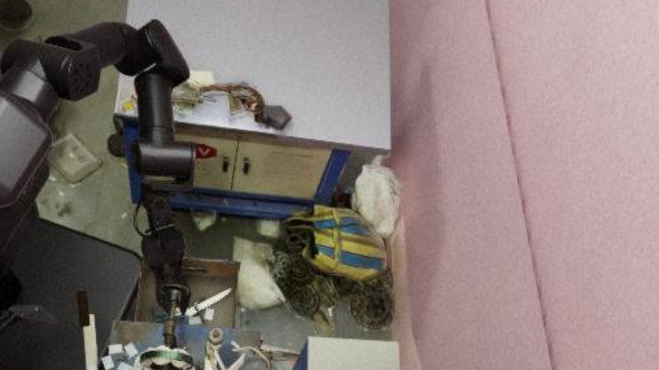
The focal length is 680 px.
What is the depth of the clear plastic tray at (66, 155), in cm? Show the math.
Real size ~ 14.0 cm
Opposite edges: (58, 172), (85, 145)
Size in pixels = sqrt((85 - 58)**2 + (172 - 145)**2) = 38 px
Distance from the camera = focal length * real size / size in pixels = 680 * 14.0 / 38 = 250.5 cm
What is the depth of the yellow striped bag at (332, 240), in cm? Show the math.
Real size ~ 36.2 cm
Opposite edges: (285, 229), (386, 253)
Size in pixels = sqrt((386 - 285)**2 + (253 - 229)**2) = 104 px
Distance from the camera = focal length * real size / size in pixels = 680 * 36.2 / 104 = 236.7 cm
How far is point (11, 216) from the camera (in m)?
1.150
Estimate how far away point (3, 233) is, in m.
1.148
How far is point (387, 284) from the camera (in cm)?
237.2
